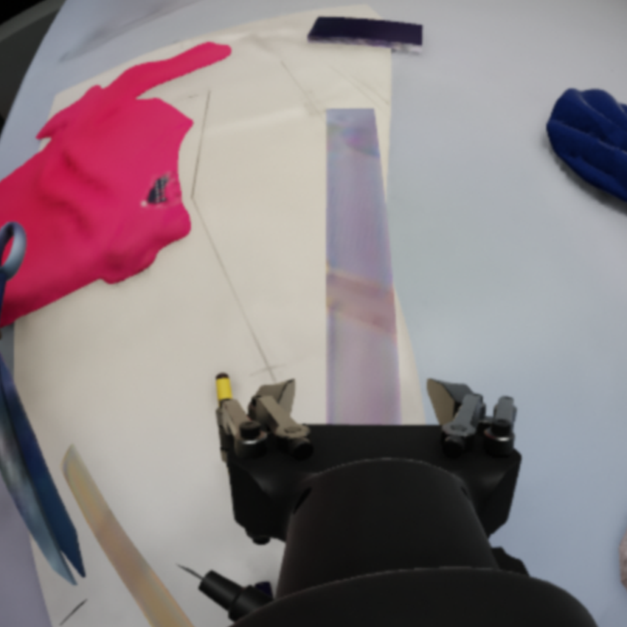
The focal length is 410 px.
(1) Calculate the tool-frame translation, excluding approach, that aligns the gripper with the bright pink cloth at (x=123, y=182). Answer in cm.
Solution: To line the gripper up with the bright pink cloth at (x=123, y=182) in its own frame, it should move 23.5 cm left and 16.3 cm up.
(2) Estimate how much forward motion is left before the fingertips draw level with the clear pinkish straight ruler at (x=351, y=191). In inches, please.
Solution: The clear pinkish straight ruler at (x=351, y=191) is 5.7 in ahead.
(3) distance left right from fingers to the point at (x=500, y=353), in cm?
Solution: From here, 11.0 cm right.
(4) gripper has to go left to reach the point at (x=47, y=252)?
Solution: Yes.
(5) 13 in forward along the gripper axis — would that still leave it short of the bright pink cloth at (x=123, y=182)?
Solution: No.
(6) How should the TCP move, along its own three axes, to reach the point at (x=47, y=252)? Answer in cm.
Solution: Using the gripper's own axes, the move from the fingertips to the point at (x=47, y=252) is 30.8 cm left, 9.7 cm up and 11.8 cm forward.
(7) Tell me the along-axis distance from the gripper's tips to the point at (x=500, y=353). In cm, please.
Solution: 6.5 cm from the fingertips.
